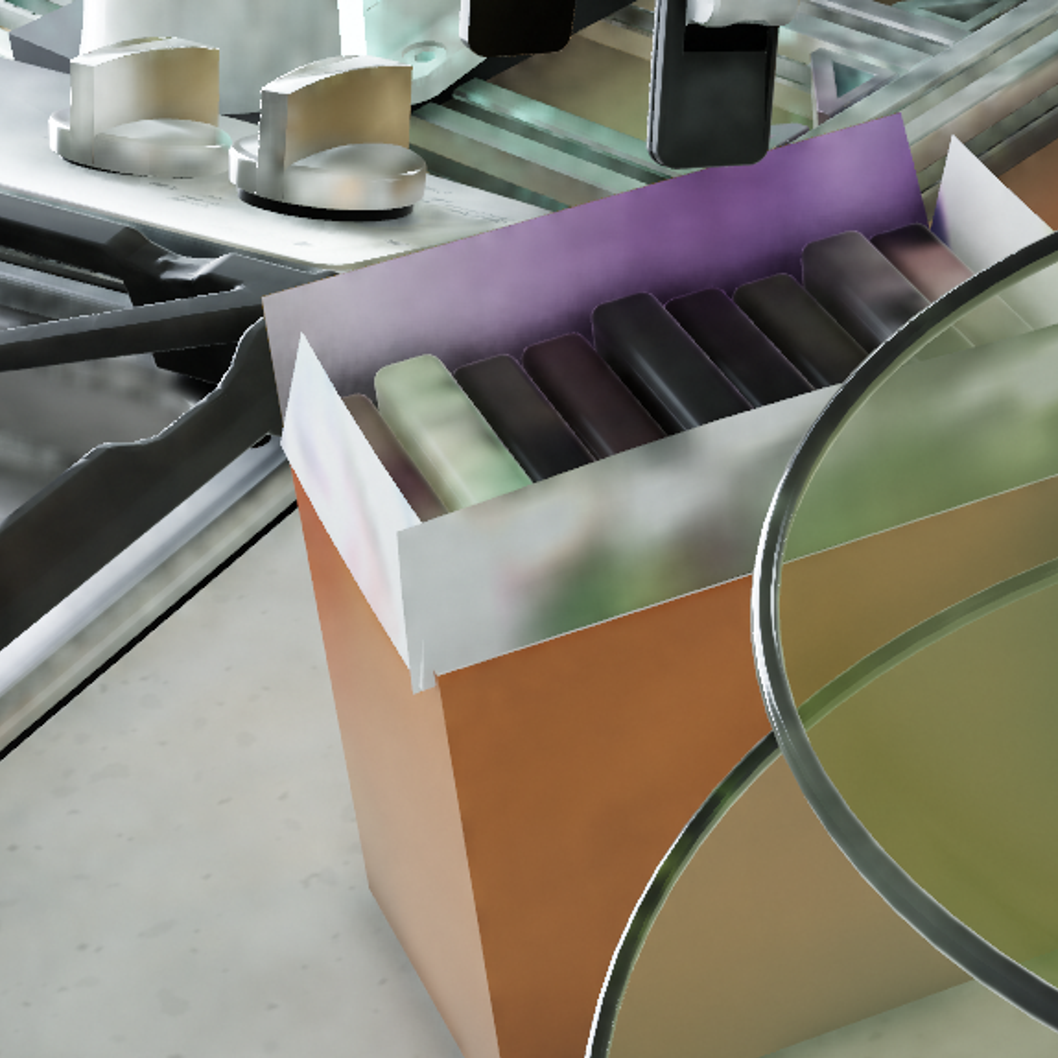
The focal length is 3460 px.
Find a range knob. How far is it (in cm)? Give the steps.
Pixel: (329, 155)
Edges: (243, 138), (409, 138)
Apparent size = 409 − 243 = 166 px
Real size ≈ 4.5 cm
Distance from the camera = focal length × real size / apparent size = 3460 × 4.5 / 166 = 93.8 cm
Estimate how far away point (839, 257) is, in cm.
65.2
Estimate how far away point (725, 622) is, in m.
0.593
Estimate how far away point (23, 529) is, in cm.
75.8
